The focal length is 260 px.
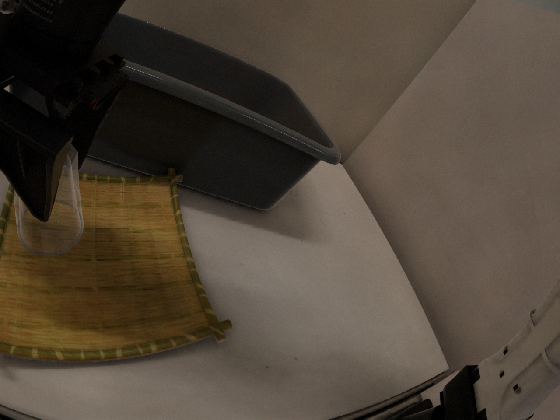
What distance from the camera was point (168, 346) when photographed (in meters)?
0.179

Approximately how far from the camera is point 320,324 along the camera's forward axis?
31.2 cm

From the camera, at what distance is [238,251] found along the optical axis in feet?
1.081

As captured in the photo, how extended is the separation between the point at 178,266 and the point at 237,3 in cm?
62.5

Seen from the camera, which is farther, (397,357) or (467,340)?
(467,340)

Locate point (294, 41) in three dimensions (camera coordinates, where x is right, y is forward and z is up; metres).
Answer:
(0.038, 0.595, 0.450)

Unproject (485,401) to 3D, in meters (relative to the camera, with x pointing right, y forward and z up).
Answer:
(0.157, 0.115, -0.146)

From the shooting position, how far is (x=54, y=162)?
3.19 inches

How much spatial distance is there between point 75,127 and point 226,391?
0.250m

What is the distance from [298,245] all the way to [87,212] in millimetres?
303

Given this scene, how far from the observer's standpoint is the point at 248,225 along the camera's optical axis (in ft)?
1.240

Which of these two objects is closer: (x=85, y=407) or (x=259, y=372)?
(x=85, y=407)

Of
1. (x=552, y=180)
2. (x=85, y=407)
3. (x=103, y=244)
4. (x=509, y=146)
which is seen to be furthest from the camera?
(x=509, y=146)

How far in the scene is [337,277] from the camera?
0.403m

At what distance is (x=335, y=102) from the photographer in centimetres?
74.2

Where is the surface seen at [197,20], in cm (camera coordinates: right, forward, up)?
(-20.9, 51.0, 47.8)

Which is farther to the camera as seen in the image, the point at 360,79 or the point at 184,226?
the point at 360,79

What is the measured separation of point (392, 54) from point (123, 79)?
0.778 m

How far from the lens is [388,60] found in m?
0.658

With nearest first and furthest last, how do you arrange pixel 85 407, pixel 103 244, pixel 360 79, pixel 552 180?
1. pixel 85 407
2. pixel 103 244
3. pixel 552 180
4. pixel 360 79

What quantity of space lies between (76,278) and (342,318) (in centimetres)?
33.0

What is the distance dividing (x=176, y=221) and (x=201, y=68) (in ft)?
1.346

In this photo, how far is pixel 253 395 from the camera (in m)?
0.200
